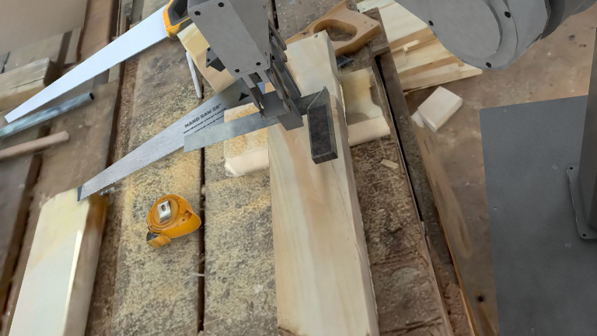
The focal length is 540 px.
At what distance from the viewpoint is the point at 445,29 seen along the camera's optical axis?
29.2cm

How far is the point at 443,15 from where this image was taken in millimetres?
284

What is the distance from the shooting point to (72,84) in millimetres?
1112

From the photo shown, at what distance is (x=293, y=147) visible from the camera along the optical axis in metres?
0.694

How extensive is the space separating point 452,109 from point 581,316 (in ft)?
3.186

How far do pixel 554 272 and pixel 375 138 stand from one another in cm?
56.2

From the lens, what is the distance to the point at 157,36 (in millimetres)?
1079

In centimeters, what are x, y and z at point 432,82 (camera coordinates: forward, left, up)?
(193.7, -48.0, 30.7)

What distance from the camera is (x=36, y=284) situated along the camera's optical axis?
0.823 meters

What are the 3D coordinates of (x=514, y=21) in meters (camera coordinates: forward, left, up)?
(0.251, -0.100, 0.068)

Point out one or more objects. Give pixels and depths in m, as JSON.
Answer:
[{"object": "orange tape measure", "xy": [174, 210], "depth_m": 0.786}, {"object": "saw", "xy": [164, 20], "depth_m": 1.071}, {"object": "try square", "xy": [314, 106], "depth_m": 0.642}, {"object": "pale wooden block", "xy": [361, 120], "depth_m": 0.741}]

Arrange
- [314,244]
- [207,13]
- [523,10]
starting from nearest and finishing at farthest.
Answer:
[523,10], [207,13], [314,244]

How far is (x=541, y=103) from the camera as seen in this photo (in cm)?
129.2

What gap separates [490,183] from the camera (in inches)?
48.26

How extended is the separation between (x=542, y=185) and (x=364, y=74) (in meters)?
0.616

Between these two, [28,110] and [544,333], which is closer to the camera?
[544,333]

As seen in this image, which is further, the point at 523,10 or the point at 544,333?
the point at 544,333

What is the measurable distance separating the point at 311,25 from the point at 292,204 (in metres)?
0.396
